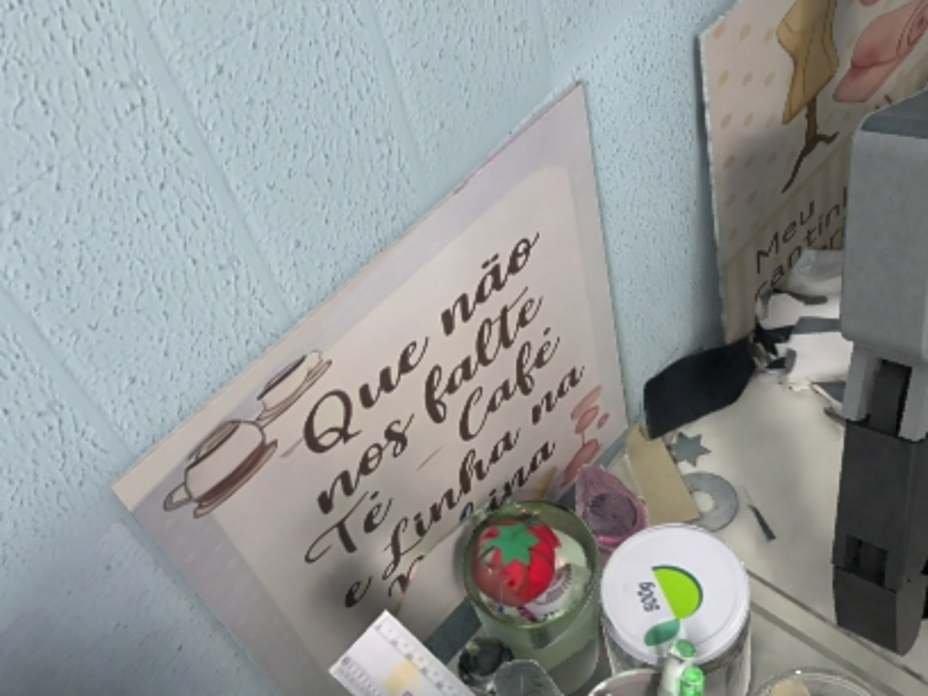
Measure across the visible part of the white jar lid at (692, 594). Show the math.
Physical span ≈ 8.3 cm
Edge pixels: (598, 594), (750, 594)
Span in pixels = 750 − 598 = 152 px
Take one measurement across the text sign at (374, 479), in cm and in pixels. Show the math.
Physical span ≈ 29.8 cm
Edge pixels: (214, 616), (606, 281)
Span in pixels = √((606 − 214)² + (616 − 281)²) = 516 px
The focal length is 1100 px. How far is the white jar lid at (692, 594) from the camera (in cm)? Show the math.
Distance = focal length × physical span ÷ span in pixels = 1100 × 8.3 ÷ 152 = 60.1 cm
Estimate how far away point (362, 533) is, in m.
0.601
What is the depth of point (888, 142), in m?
0.484
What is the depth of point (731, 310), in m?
0.781
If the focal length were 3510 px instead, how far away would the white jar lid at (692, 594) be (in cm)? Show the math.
Distance = focal length × physical span ÷ span in pixels = 3510 × 8.3 ÷ 152 = 191.7 cm
